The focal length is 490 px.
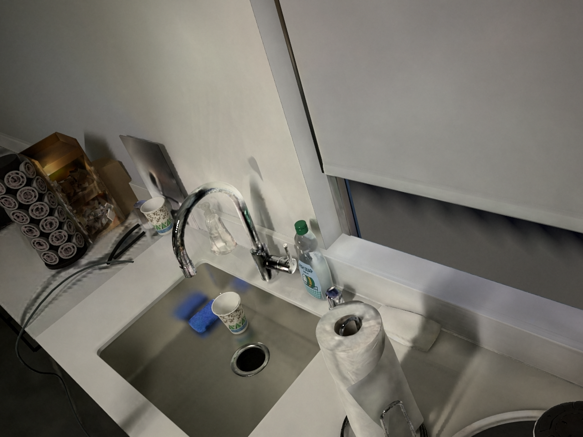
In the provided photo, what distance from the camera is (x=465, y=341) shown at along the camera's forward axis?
3.473 ft

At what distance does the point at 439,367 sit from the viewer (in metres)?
1.026

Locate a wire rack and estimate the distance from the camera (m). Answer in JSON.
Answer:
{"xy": [404, 412], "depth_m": 0.787}

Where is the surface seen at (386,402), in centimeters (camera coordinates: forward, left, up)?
(77.5, -15.0, -29.1)

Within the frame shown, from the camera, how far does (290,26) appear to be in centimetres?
94.9

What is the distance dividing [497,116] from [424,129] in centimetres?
14.0

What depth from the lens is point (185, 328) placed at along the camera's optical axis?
1558 millimetres

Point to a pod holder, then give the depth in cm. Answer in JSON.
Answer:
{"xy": [20, 185], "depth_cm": 153.9}

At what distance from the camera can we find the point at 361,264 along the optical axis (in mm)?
1180

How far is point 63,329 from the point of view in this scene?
4.764 feet

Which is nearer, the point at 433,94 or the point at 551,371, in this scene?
the point at 433,94

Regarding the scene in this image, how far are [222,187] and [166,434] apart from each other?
56.6 cm

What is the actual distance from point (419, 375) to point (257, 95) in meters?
0.685

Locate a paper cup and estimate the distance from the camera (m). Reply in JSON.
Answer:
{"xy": [223, 306], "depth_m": 1.486}

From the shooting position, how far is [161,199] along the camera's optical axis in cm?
169.1

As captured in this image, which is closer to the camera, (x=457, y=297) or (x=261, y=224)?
(x=457, y=297)

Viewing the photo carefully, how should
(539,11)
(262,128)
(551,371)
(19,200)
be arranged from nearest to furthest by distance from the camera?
(539,11) → (551,371) → (262,128) → (19,200)

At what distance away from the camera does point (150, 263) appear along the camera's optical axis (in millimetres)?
1598

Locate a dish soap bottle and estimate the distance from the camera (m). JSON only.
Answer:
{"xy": [307, 248], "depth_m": 1.169}

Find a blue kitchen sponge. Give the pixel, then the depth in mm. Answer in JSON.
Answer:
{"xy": [203, 317], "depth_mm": 1544}

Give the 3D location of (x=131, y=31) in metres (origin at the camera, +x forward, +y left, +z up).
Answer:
(1.227, 0.402, 0.470)

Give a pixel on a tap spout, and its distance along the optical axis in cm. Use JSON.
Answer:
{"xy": [176, 237], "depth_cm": 108.6}

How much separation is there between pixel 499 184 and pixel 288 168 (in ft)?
1.552
